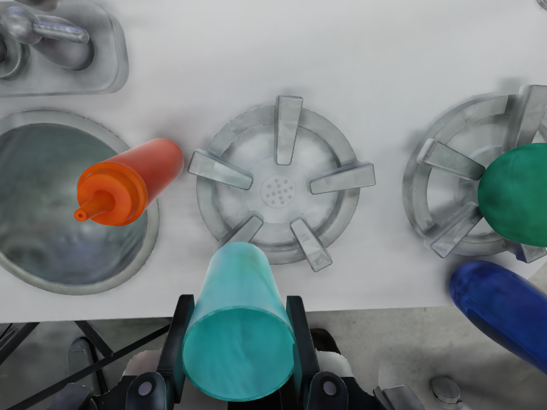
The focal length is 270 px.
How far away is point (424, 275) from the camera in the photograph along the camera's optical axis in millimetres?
270

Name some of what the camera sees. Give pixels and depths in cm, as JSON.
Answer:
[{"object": "teal cup", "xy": [237, 323], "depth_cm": 15.9}, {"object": "red ketchup bottle", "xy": [150, 174], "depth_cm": 14.6}, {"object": "faucet handle", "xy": [54, 37], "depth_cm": 12.8}]

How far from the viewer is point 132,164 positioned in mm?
136

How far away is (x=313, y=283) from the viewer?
0.262 meters

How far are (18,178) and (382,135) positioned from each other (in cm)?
32.6

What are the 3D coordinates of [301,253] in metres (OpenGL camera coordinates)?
(0.022, -0.040, -0.237)

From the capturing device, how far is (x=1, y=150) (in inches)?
8.12

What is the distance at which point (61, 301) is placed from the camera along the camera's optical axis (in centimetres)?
24.4

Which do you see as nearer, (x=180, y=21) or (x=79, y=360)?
(x=180, y=21)

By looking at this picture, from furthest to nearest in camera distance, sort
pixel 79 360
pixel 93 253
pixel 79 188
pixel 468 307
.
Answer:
pixel 79 360, pixel 93 253, pixel 468 307, pixel 79 188

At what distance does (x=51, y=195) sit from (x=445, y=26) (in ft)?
1.227

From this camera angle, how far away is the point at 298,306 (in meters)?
0.127

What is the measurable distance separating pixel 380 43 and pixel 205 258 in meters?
0.220

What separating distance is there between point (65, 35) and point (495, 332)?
0.342 meters

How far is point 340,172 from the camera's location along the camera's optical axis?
205mm

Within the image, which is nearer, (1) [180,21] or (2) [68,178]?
(1) [180,21]

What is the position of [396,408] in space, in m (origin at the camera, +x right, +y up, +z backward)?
(0.036, -0.061, -0.090)

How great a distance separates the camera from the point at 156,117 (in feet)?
0.663
